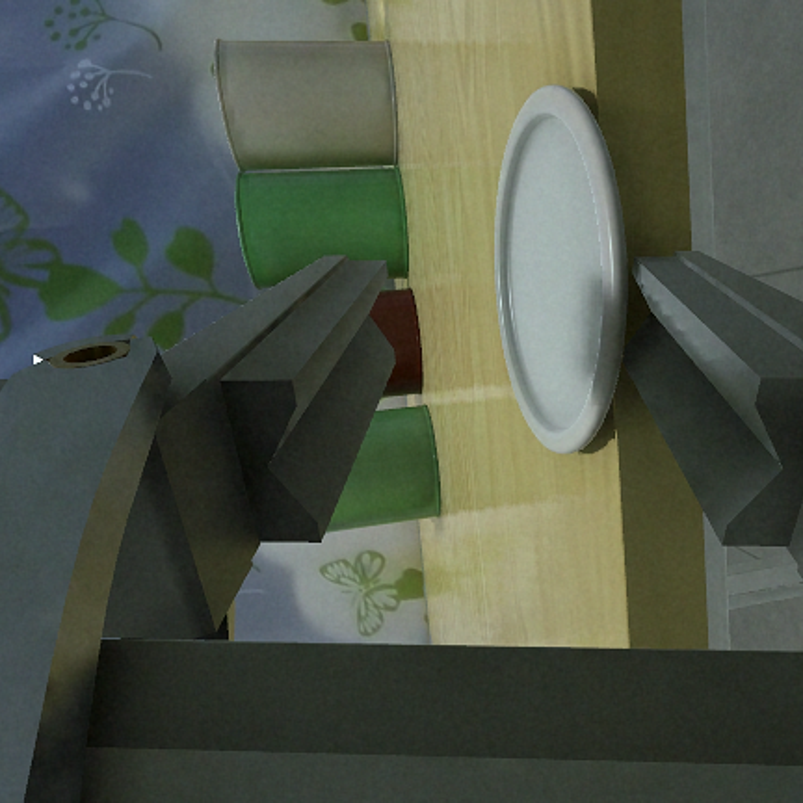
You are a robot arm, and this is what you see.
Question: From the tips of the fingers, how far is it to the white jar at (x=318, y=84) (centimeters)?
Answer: 43.6 cm

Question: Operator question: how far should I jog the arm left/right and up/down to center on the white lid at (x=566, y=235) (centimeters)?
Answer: Right: 1.3 cm / up: 1.0 cm

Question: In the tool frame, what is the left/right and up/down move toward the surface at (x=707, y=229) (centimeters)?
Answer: Right: 5.6 cm / up: 0.7 cm

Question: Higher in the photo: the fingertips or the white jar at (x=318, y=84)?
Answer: The white jar at (x=318, y=84)

